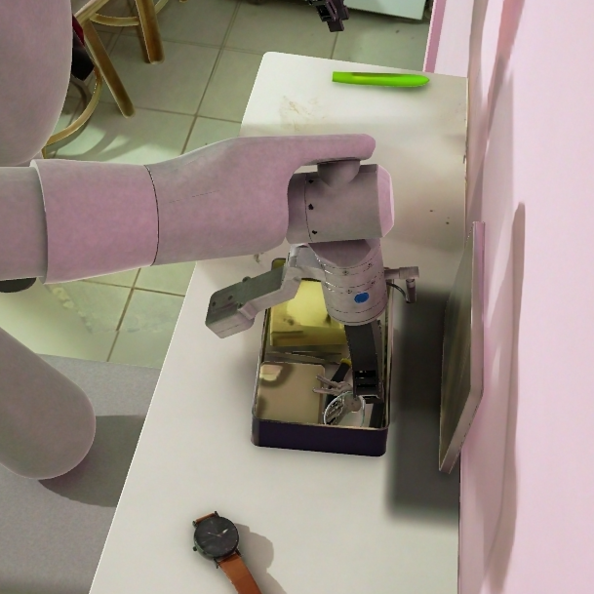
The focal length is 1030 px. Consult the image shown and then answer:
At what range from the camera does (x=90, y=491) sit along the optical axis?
176.2 cm

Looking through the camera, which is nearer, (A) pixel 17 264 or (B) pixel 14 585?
(A) pixel 17 264

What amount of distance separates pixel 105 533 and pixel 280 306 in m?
0.742

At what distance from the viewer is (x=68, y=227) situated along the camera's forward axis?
2.362ft

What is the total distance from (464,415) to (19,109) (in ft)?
1.876

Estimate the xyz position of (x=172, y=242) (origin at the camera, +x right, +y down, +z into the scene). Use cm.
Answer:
(-9.2, -4.0, 76.2)

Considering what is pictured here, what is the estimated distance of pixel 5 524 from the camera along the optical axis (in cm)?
171.3

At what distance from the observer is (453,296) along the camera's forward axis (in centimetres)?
113.9

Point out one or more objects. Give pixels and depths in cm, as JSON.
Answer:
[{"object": "long green strip", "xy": [370, 80], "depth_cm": 145.8}, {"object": "brown strap watch", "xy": [217, 536], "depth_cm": 96.2}, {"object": "rectangular tin lid", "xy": [466, 289], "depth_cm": 105.3}]

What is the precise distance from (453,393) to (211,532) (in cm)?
27.4

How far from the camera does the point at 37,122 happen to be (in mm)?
1156

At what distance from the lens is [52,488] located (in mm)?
1763

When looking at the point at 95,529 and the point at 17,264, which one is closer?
the point at 17,264

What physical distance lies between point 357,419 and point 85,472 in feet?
2.785

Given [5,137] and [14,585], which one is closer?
[5,137]

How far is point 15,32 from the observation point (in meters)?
1.052

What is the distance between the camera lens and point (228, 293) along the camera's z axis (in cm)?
95.9

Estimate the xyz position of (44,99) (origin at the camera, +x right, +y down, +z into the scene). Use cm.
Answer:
(-28.0, -21.8, 114.5)
